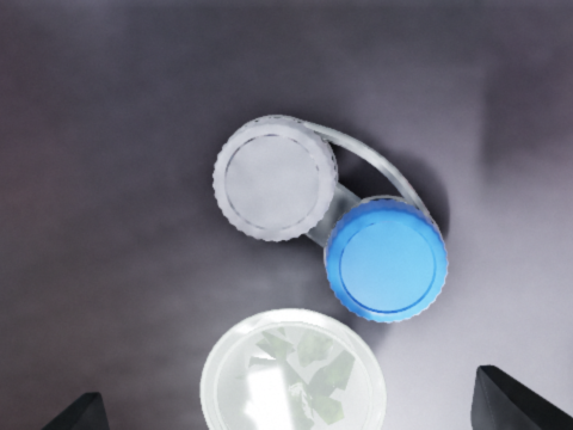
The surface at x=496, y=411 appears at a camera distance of 0.10 m.
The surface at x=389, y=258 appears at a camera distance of 0.14 m.
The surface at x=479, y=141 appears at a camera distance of 0.15 m.
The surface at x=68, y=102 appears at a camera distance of 0.15 m.
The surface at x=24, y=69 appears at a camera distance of 0.15 m.
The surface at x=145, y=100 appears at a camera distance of 0.15 m.
